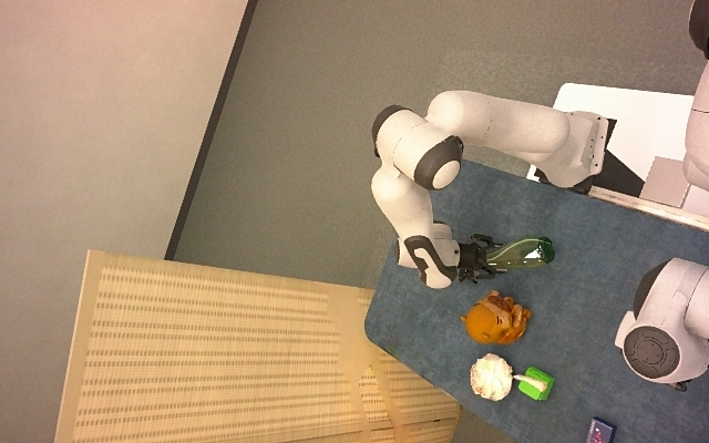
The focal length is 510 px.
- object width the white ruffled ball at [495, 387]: 0.4 ft
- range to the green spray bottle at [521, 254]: 4.6 ft
